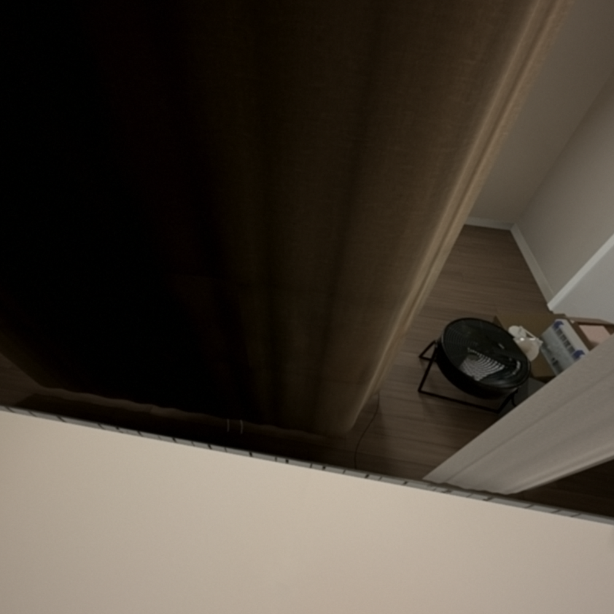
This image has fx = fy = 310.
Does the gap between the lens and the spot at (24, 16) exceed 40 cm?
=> yes
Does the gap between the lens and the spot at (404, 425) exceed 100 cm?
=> yes
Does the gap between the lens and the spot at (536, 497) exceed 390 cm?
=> no
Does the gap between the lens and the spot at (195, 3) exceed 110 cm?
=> no
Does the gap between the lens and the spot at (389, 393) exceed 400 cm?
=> no
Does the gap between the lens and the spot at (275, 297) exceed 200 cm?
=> no
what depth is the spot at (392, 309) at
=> 97.5 cm
